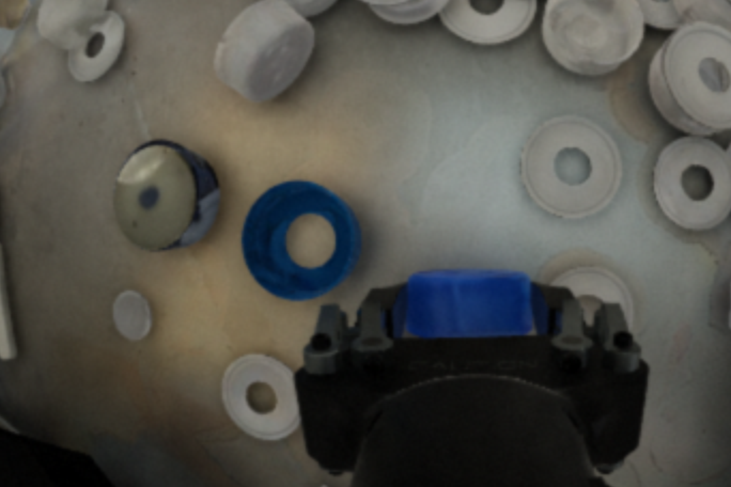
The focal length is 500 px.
How far does the hand have to reach forward to get level with the blue cap at [278, 265] in millimeters?
Around 25mm forward.

How far does the hand have to reach forward to get level with the white washer at [714, 39] in millimeters?
Around 19mm forward.

Sideways move to line up with the blue cap at [278, 265], please. (Unit: millimeters)
My estimate is 104mm to the left.

So is the white washer at [714, 39] left of the fingers, or right of them?
Hmm, right.

